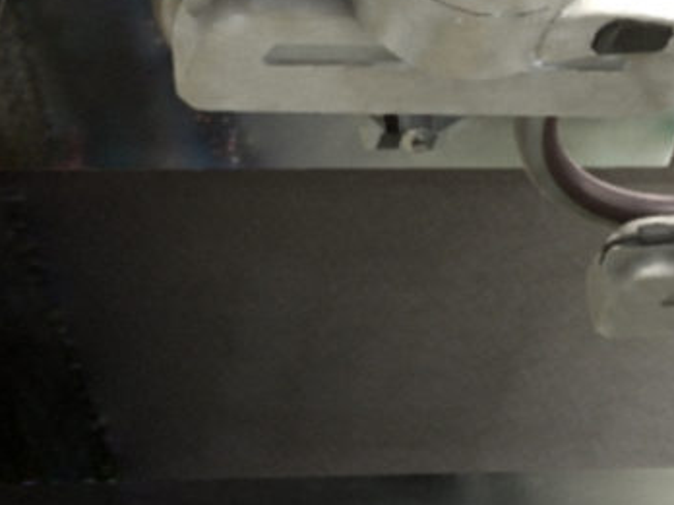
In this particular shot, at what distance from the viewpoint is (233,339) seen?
176.7cm

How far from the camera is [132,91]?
4.575ft

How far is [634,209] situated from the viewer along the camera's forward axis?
52.97 inches

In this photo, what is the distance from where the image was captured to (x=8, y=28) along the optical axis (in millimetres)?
1344

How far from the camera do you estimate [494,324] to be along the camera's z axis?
5.855 ft

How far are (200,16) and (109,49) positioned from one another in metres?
0.443

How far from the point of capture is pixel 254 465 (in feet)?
6.232

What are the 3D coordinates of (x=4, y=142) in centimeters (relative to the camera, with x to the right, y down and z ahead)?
(-18.9, -6.3, 141.7)

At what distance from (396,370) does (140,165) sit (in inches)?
16.83

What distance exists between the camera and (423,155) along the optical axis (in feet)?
4.803

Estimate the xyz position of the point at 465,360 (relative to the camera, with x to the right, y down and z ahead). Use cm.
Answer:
(9.4, 7.9, 181.8)

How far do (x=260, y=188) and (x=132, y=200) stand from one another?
0.276 feet

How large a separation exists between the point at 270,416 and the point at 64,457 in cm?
15.9

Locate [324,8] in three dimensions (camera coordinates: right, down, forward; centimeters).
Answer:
(-0.5, -9.0, 91.5)

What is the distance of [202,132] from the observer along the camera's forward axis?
4.684ft

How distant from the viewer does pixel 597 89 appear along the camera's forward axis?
97.6 cm

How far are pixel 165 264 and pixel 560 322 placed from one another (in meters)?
0.299
